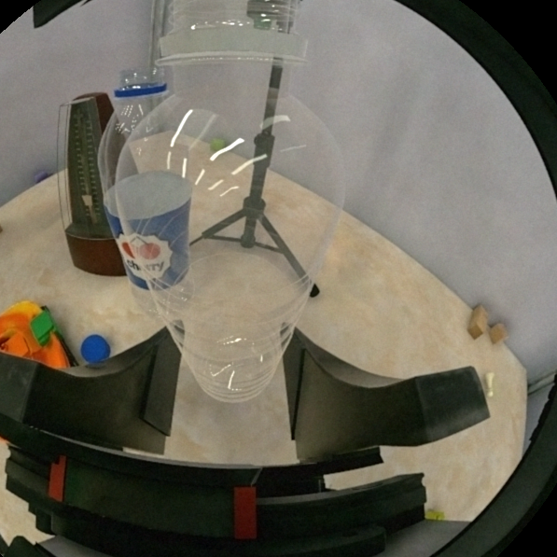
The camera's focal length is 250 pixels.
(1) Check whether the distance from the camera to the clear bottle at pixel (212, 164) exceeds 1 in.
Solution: Yes.
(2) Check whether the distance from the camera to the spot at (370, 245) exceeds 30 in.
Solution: No.
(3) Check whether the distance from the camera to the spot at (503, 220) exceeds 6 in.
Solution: Yes.
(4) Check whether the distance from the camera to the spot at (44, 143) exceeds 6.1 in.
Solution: Yes.
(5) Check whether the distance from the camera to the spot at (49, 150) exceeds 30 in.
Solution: No.
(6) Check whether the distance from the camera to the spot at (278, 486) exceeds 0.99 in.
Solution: Yes.
